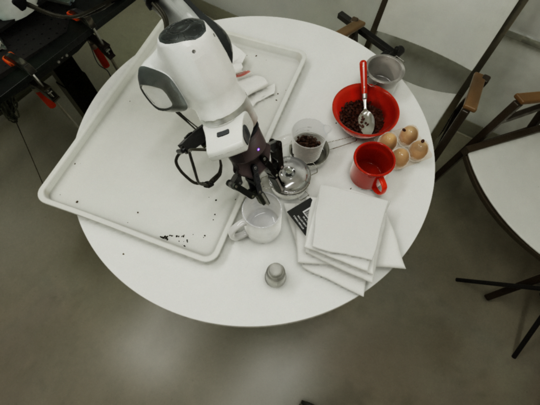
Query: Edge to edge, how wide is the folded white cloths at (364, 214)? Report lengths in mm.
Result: 134 millimetres
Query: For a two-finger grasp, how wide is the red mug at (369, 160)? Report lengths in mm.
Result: 82 millimetres
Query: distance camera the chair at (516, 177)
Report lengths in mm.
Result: 1230 millimetres
